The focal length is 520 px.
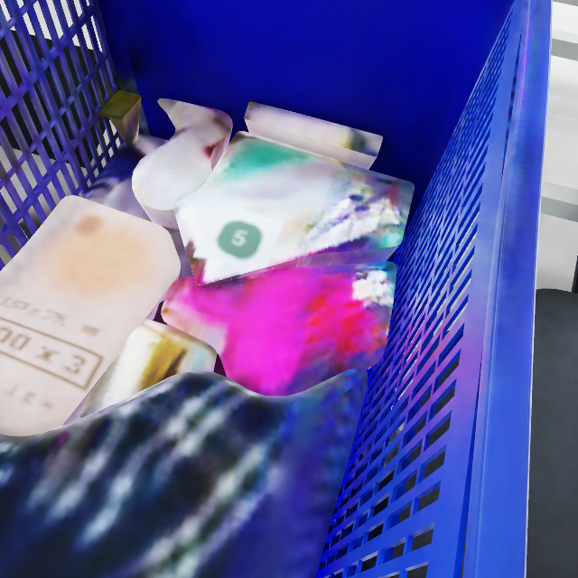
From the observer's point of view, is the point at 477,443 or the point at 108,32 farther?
the point at 108,32

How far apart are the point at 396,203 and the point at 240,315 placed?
0.19m

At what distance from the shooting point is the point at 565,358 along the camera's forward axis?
0.53m

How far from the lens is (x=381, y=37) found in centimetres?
48.5

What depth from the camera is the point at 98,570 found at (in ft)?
0.98

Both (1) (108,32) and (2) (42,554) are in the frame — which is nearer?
(2) (42,554)

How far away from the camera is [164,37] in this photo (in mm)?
548

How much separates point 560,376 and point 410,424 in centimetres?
29.6

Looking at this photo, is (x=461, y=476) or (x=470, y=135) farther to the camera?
(x=470, y=135)

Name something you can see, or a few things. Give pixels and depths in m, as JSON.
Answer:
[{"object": "tapered block", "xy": [121, 107], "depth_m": 0.562}]

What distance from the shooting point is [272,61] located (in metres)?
0.54

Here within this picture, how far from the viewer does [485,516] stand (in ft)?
0.55

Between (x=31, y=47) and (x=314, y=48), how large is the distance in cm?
25.6

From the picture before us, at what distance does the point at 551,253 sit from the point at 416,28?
0.68m

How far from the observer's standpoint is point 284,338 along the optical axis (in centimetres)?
43.1

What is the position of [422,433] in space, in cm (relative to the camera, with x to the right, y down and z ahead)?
(6.8, 7.4, 26.5)

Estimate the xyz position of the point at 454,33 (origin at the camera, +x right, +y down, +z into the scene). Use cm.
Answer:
(14.8, -22.8, 46.4)

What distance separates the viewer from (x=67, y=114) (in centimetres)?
50.7
